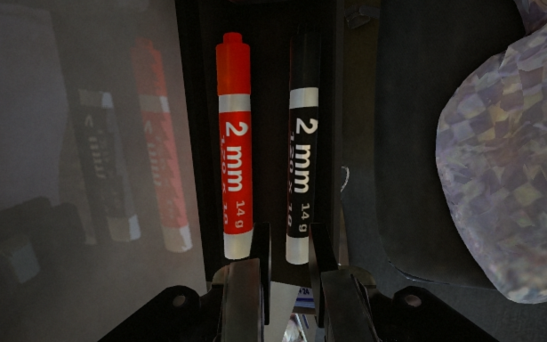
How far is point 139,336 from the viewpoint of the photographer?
0.294 ft

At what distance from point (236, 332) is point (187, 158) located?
0.119 m

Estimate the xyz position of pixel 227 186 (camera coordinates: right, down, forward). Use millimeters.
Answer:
(-25, 8, 187)

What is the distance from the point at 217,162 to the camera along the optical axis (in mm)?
206

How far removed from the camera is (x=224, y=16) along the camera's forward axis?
0.587 feet

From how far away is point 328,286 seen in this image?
95 mm

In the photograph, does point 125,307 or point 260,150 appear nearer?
point 125,307

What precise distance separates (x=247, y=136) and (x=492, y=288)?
11.45 inches

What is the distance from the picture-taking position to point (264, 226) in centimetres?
14.4

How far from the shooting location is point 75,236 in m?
0.117

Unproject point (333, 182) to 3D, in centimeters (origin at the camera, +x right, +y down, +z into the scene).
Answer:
(3.0, 0.6, 17.2)

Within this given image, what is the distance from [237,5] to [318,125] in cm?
7.4

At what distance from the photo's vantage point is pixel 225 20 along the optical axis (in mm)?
179

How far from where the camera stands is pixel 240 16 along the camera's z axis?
17.6 centimetres

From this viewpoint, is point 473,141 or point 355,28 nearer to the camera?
point 473,141

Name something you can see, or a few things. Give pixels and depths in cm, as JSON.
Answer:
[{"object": "black marker", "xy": [301, 161], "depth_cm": 17.0}, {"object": "red marker", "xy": [237, 85], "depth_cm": 17.1}]

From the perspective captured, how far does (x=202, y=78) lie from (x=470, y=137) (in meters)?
0.218
